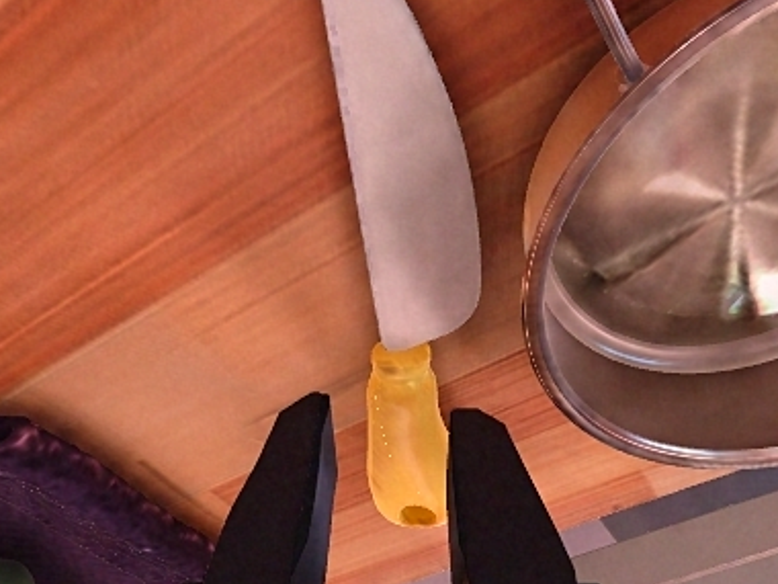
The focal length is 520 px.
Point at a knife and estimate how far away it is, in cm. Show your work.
Location: (414, 201)
Edge pixels: (362, 234), (476, 222)
Span in the image = √((476 − 362)² + (234 − 222)²) = 115 px
Actual span ≈ 2.3 cm
Distance from the camera = focal length × actual span ÷ span in the image = 520 × 2.3 ÷ 115 = 10.4 cm
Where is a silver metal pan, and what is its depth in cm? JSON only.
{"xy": [725, 171], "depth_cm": 10.3}
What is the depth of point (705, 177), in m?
0.104
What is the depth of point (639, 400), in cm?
11.5
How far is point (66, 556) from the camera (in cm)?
16.0
